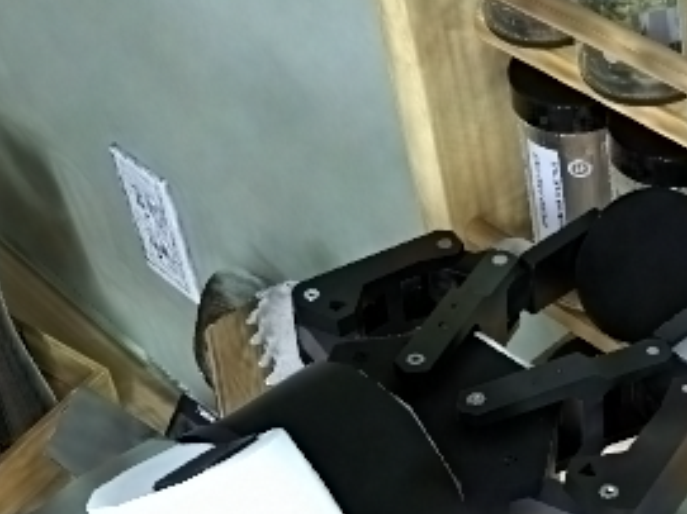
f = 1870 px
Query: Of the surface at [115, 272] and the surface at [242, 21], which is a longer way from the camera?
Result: surface at [115, 272]
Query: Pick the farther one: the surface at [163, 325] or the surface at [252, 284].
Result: surface at [163, 325]
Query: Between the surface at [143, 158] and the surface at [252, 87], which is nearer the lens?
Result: surface at [252, 87]
